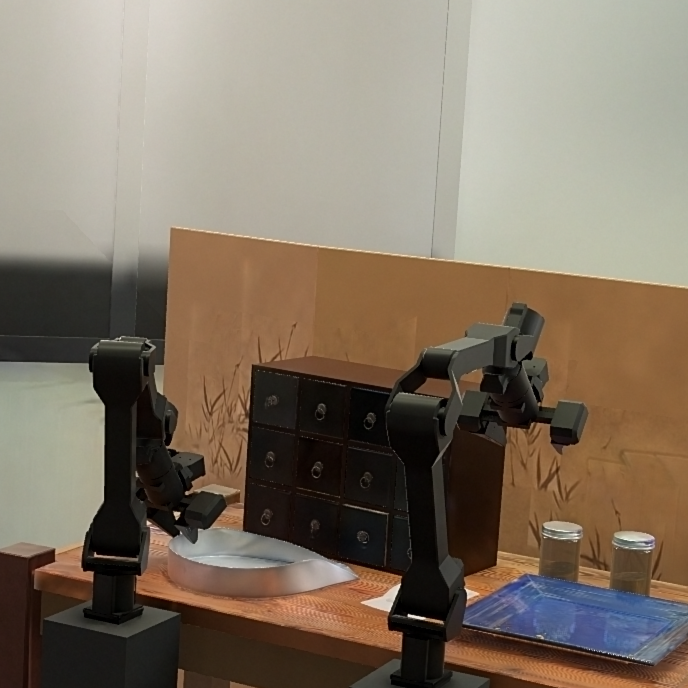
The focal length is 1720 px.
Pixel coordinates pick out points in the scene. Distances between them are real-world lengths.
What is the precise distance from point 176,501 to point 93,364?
1.322 feet

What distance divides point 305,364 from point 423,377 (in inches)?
29.65

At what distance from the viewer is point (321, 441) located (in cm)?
282.0

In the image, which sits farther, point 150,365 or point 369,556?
point 369,556

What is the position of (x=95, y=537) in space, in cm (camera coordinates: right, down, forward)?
(-35.1, 27.3, 243.8)

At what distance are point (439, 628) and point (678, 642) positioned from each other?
39.8cm

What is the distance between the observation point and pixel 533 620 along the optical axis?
251.6 cm

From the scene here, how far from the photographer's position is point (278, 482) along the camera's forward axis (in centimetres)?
287.8

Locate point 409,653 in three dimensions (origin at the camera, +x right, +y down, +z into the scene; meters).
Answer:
(0.084, 0.399, 2.221)

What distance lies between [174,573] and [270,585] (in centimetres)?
15.7

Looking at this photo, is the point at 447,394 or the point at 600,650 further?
the point at 447,394

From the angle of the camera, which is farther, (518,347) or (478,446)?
(478,446)

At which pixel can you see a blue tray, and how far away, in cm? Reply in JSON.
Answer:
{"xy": [528, 598], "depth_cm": 261.2}

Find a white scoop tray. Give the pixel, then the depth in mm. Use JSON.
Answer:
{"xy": [233, 571], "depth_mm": 2568}

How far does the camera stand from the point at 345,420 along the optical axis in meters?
2.79

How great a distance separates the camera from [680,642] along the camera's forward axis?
2400 mm

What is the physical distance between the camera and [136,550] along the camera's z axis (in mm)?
2439

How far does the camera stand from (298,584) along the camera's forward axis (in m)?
2.62

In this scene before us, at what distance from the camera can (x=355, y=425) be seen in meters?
2.78
